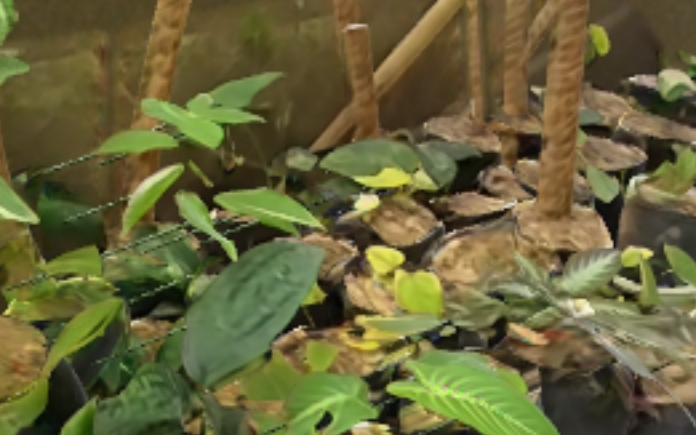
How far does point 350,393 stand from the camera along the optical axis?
0.67 meters

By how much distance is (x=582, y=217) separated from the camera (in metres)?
1.19

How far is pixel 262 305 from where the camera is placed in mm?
645

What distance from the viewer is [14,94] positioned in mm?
954

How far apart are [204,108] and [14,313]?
0.33 meters

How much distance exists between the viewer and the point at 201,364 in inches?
24.90

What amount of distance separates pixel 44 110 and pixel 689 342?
62.2 centimetres

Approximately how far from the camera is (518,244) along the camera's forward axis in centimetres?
111.5

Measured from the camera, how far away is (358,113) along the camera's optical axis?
125.8cm

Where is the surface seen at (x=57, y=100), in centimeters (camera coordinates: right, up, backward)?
(-28.6, 11.5, -98.7)

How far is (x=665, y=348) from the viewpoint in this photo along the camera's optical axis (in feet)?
2.79

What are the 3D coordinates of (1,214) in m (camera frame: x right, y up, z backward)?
(-0.196, 0.002, -0.560)

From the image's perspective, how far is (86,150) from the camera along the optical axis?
3.355 feet

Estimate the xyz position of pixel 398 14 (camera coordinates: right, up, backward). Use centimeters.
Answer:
(6.0, 25.0, -129.4)
